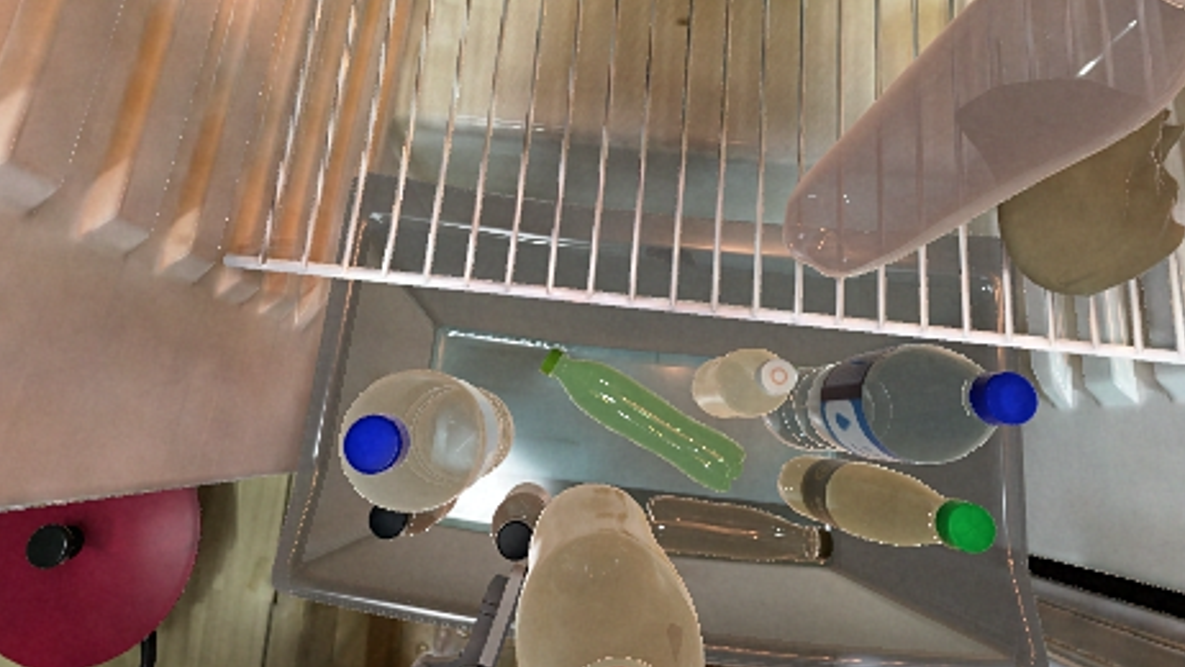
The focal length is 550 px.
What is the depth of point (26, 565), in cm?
60.1
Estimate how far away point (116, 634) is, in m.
0.60
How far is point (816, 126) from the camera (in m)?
0.48
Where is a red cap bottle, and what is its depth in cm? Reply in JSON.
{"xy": [575, 611], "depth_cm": 17.0}
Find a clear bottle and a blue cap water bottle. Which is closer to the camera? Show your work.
Clear bottle: at (691, 519), depth ≈ 54.4 cm
Blue cap water bottle: at (863, 404), depth ≈ 39.0 cm
Comparison: 39.0 < 54.4
Closer: blue cap water bottle
